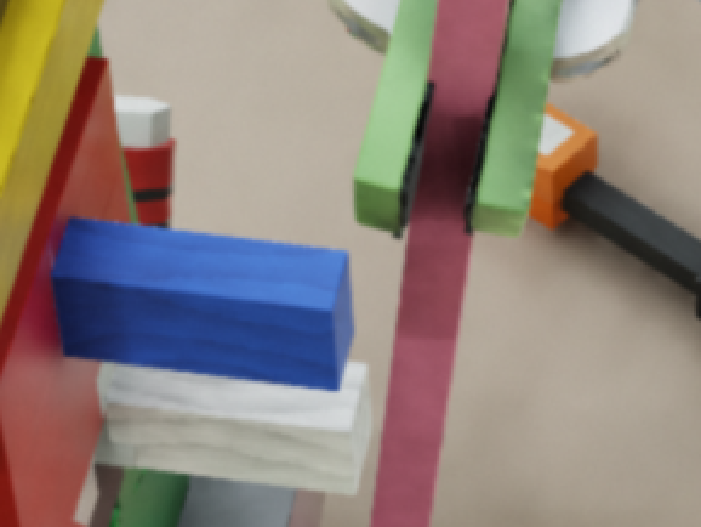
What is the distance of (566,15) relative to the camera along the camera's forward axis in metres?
0.541

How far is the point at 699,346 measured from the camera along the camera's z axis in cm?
74.1

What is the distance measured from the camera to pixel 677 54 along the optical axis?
79.6 centimetres

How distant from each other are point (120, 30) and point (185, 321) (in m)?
0.368

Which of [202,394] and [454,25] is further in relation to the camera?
[454,25]

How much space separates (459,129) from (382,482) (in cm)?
9.0

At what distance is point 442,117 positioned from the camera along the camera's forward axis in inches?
21.24

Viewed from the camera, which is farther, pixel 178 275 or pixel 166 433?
pixel 166 433

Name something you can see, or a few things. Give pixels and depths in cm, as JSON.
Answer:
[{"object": "rod", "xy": [442, 299], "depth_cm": 57.1}]

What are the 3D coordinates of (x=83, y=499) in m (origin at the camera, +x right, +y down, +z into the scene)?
(-0.036, 0.032, 0.487)

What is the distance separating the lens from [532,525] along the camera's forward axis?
0.713m

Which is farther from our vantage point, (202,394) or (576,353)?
(576,353)

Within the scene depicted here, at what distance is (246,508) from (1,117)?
0.213 metres

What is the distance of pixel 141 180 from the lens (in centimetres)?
60.2

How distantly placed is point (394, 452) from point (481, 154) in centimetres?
8.6

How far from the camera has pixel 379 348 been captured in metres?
0.745

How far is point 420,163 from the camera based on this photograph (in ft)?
1.797

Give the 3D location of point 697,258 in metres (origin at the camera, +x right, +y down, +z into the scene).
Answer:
(0.071, -0.001, 0.742)
